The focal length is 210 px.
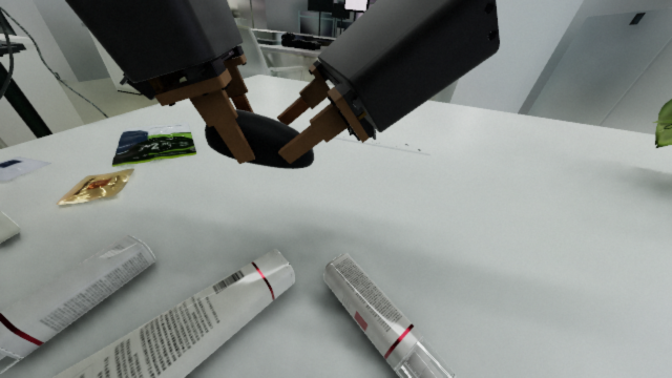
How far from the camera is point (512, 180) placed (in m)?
0.426

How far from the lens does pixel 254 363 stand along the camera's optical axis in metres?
0.161

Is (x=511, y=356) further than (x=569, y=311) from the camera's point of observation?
No

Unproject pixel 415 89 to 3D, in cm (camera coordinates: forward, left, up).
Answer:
(13.8, -5.1, 6.4)

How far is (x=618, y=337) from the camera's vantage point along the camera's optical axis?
0.660ft

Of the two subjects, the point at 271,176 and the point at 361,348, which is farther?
the point at 271,176

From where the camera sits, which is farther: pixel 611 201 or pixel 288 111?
pixel 611 201

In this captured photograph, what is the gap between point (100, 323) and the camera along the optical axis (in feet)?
0.567

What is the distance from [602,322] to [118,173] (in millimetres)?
614

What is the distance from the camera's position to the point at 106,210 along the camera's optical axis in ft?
0.879

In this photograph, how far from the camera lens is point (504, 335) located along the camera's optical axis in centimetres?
19.3

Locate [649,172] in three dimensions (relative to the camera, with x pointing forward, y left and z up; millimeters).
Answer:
(517, -756, 39)

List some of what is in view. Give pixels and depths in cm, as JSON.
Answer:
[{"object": "gold sachet", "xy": [85, 193], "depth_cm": 28.2}, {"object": "face mask packet", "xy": [167, 142], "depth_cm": 40.4}, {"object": "white squeeze tube", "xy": [162, 349], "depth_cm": 14.2}, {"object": "white cosmetic bottle", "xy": [354, 297], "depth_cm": 17.9}, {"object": "small white sample packet", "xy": [23, 167], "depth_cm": 31.6}]

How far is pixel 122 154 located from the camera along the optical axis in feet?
1.211

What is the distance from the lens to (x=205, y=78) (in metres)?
0.118

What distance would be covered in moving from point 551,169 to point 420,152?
0.967ft

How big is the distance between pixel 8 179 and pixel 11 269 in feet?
0.643

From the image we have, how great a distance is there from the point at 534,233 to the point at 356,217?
25.7cm
